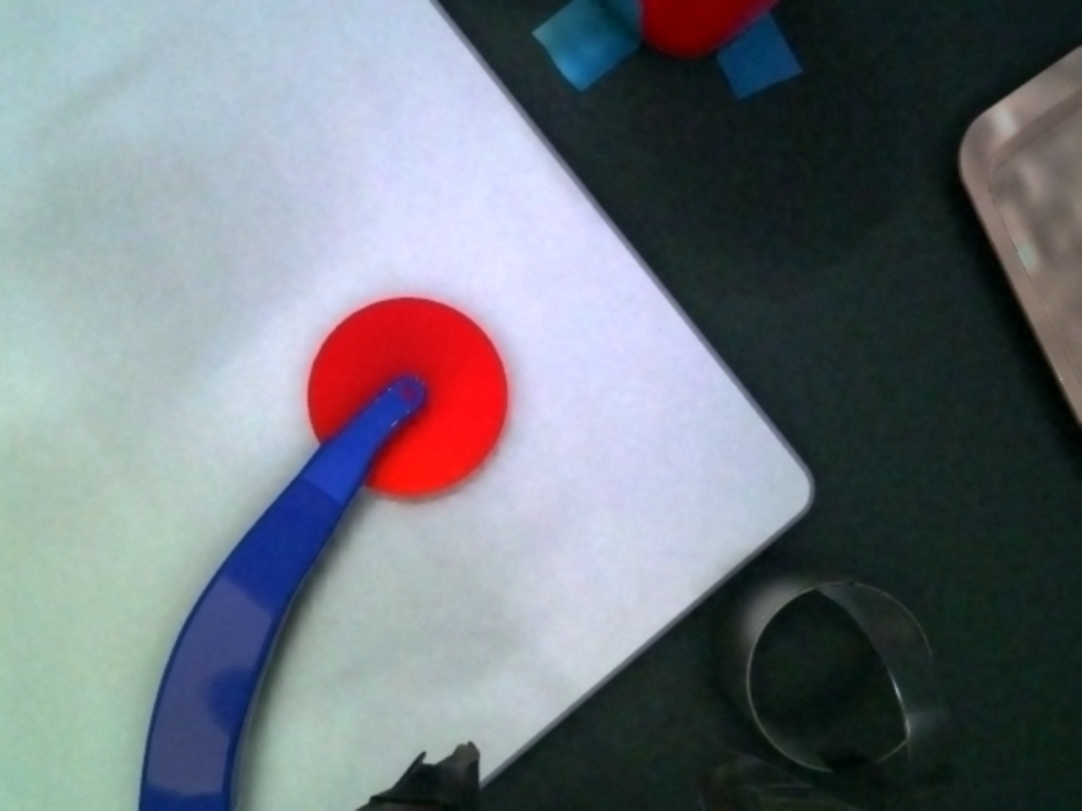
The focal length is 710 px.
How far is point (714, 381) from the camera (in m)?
0.23
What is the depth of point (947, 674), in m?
0.24
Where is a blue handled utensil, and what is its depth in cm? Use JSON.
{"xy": [428, 396], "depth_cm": 21.6}
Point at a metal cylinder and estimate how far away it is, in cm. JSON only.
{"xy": [912, 710], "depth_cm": 16.3}
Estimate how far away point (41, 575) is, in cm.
21.2
